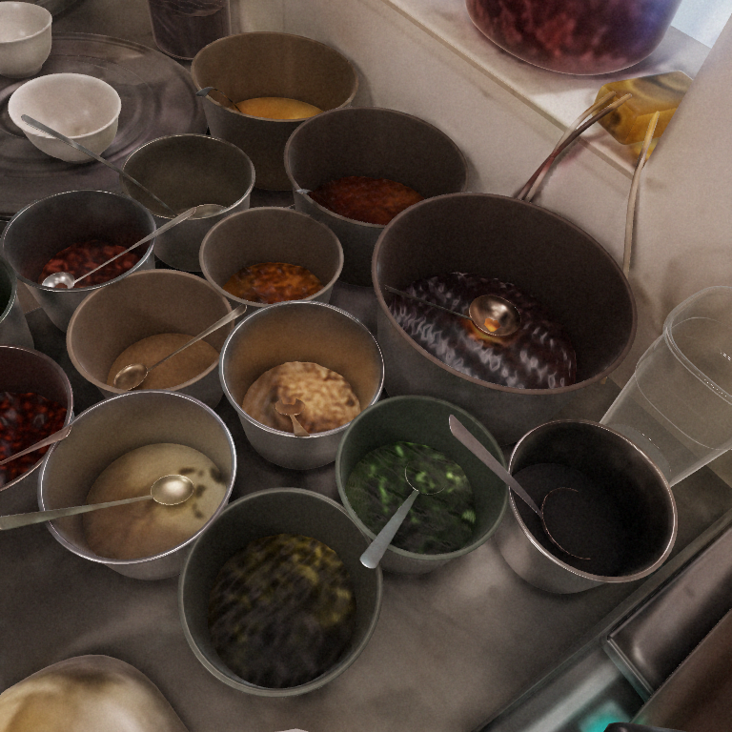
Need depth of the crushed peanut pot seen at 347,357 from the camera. About 57.0 cm from the camera.
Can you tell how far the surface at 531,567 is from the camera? 47.8 cm.
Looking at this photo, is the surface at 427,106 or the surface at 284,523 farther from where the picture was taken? Farther: the surface at 427,106
